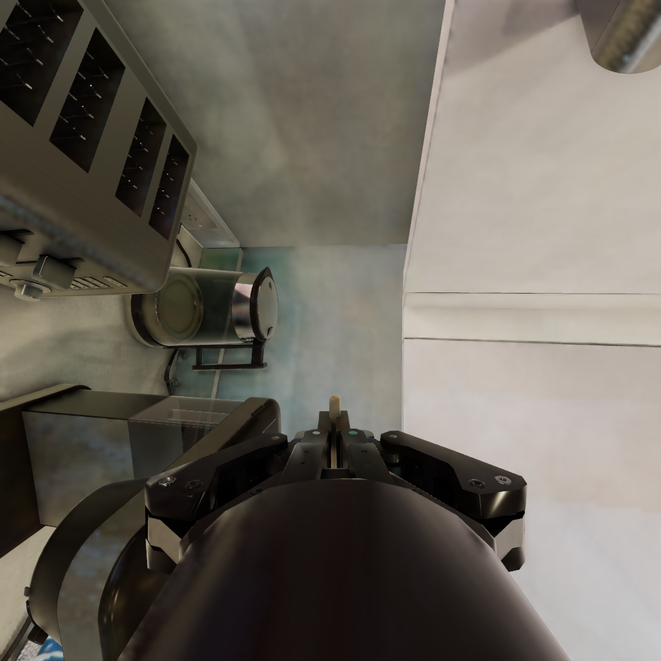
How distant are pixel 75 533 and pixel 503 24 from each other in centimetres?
37.1

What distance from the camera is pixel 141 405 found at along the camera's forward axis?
1.256ft

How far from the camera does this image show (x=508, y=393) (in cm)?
25.3

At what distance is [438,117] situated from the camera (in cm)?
11.4

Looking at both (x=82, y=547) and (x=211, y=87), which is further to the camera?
(x=211, y=87)

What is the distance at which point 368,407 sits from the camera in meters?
0.628

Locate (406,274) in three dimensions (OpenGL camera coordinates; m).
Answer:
(0.059, 0.043, -0.230)

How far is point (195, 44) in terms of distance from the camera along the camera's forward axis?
0.374 meters

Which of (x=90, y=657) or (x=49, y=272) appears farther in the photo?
(x=49, y=272)

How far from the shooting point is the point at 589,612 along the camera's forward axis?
0.204 metres

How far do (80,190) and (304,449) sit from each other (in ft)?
1.055

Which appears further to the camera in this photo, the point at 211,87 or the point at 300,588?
the point at 211,87

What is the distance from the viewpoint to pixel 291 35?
35.7 centimetres

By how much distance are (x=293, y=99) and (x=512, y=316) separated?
41.5 centimetres

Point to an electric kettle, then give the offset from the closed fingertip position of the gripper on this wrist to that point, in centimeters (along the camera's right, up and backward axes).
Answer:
(203, 323), offset (-23.4, 7.3, -36.1)

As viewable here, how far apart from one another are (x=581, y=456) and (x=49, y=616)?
403 millimetres

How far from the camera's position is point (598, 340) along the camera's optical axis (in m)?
0.255

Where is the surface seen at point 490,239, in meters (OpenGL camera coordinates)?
(0.096, 0.055, -0.181)
